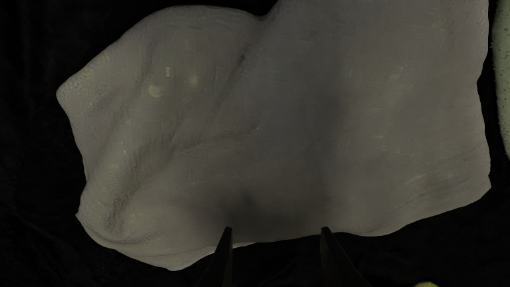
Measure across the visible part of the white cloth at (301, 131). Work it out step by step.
Physical span ≈ 23.5 cm
Opposite edges: (75, 143), (484, 122)
Span in pixels = √((484 - 75)² + (143 - 122)²) = 410 px
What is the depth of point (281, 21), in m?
0.13
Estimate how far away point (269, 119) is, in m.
0.15
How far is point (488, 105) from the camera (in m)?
0.18
